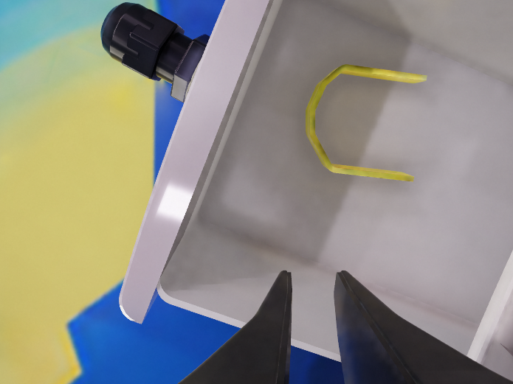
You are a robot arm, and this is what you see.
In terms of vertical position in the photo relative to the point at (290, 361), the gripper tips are further up.
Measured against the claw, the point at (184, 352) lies left.
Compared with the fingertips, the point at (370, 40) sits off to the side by 3.7 centimeters to the right.
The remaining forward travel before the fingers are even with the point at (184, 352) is 4.7 centimeters.
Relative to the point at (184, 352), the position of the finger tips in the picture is higher.
